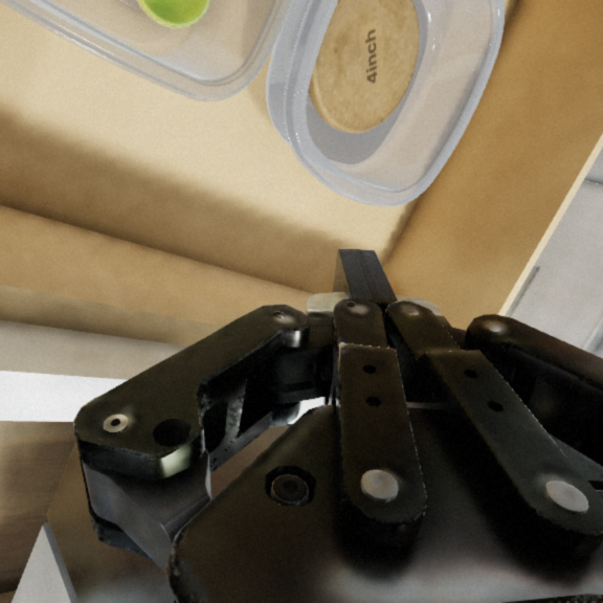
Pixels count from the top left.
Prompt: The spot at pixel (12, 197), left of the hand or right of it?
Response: Left

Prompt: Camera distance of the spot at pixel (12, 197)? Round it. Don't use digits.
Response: Eleven inches

